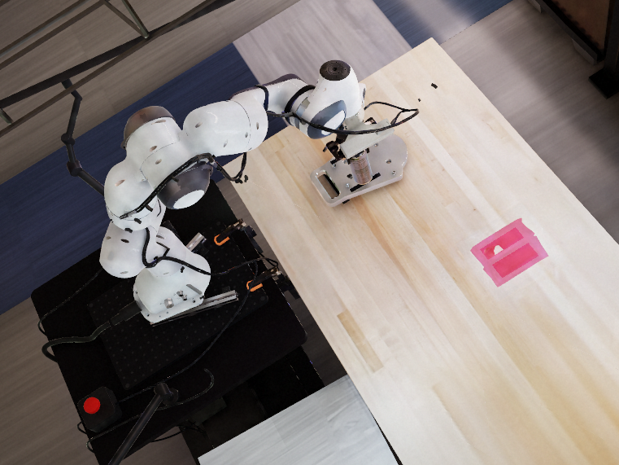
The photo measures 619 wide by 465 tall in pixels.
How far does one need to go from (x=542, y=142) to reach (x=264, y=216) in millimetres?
1260

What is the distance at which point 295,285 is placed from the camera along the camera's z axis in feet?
7.14

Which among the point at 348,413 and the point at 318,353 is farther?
the point at 318,353

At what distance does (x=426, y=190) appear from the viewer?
2.20 m

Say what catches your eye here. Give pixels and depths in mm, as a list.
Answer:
- red sheet (528,261): 2041 mm

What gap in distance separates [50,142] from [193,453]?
1649mm

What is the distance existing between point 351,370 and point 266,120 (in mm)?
726

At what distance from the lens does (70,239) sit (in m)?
3.34

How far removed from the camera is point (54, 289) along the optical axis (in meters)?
2.34

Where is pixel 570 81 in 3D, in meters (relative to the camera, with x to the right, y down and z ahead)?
(1.006, -0.583, 3.076)

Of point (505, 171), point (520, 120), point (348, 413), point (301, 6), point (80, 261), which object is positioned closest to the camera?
point (348, 413)

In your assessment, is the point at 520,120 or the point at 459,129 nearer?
the point at 459,129

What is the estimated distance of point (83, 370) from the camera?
220.0 cm

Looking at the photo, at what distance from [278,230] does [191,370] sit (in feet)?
1.52

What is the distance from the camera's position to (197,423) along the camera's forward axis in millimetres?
2657

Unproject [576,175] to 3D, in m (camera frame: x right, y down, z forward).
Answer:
(0.972, -0.207, 2.905)

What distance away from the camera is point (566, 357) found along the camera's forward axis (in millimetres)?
1918

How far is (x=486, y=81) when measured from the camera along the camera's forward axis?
316.9cm
